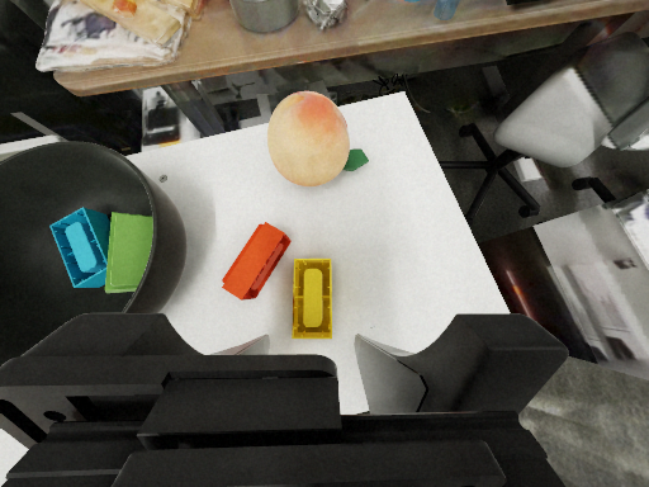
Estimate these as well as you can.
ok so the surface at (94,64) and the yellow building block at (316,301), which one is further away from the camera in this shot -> The surface at (94,64).
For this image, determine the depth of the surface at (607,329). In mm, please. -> 353 millimeters.
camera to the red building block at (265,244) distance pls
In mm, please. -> 172 millimeters.
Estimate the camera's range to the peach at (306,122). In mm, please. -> 147 millimeters.
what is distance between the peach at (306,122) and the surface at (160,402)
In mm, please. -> 160 millimeters.
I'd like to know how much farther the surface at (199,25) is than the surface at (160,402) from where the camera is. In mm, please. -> 337 millimeters.
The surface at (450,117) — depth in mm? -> 1047 millimeters.
